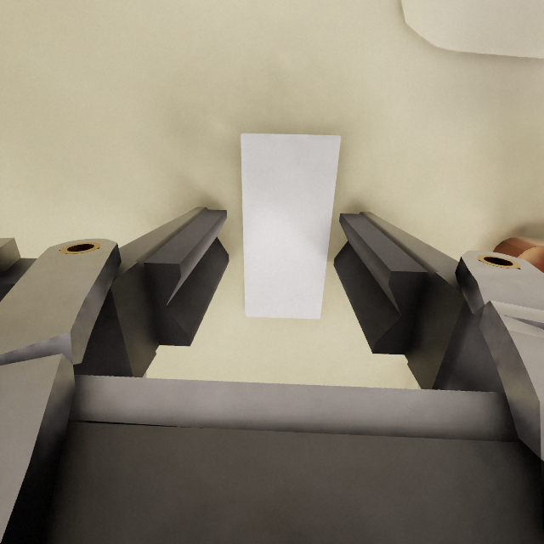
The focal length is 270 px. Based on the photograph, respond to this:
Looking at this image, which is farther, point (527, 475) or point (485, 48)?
point (485, 48)

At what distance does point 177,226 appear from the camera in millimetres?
79

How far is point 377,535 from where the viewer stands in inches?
0.65

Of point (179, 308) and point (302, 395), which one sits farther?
point (179, 308)

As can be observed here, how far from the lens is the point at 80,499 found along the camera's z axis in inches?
0.70

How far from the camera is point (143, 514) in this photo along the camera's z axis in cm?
1.7

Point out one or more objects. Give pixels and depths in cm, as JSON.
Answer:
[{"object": "white card", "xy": [274, 191], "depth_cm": 10.0}]

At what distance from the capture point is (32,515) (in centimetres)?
1.5

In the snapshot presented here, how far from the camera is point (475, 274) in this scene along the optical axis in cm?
4.1

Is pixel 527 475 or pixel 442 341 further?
pixel 442 341

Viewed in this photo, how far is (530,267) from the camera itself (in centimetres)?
4.4

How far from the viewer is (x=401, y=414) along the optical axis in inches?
0.99

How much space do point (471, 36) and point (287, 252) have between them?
86mm

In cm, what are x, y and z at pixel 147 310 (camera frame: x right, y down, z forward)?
(-2.7, 0.8, 5.9)

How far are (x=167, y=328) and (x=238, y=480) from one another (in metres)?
0.049

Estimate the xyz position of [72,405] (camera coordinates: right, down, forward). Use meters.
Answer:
(-0.018, 0.012, 0.025)
